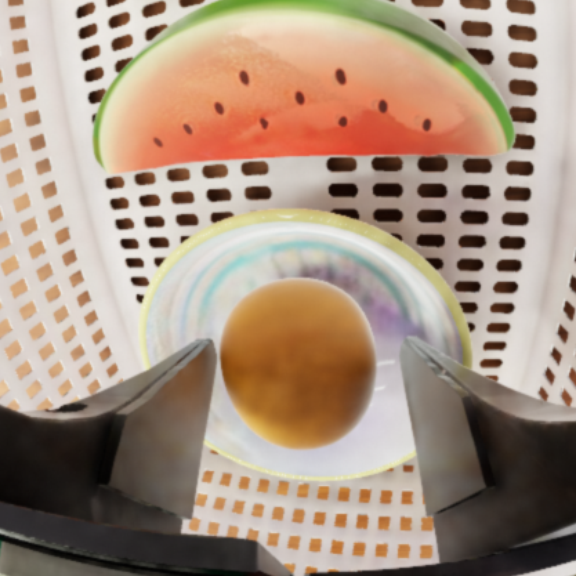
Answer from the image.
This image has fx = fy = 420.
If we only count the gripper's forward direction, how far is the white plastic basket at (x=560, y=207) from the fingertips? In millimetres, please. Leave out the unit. 26
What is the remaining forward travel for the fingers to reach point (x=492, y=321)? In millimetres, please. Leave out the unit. 13
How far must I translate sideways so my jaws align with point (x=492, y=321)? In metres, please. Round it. right by 0.08
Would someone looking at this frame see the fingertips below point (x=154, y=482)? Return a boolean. False
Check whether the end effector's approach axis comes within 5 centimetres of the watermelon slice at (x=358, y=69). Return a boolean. False
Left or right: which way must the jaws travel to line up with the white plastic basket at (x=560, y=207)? right
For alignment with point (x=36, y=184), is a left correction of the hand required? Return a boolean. True
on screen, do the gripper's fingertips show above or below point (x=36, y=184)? Below
